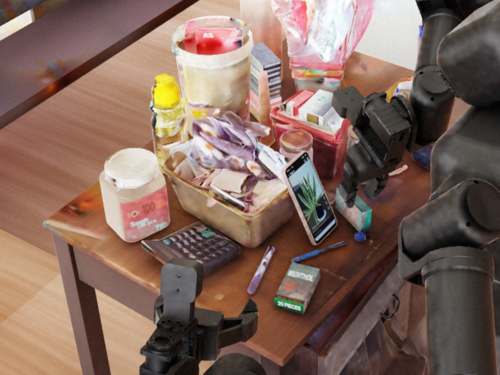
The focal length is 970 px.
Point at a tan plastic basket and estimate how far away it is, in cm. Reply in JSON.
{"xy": [232, 222], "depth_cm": 180.0}
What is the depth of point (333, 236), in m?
1.85
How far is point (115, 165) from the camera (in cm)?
180.7
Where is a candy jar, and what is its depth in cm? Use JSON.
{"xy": [134, 220], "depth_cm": 181.4}
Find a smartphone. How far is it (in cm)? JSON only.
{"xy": [294, 178], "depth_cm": 178.8}
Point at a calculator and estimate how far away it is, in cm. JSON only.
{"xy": [208, 245], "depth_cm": 181.2}
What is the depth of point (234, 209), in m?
1.75
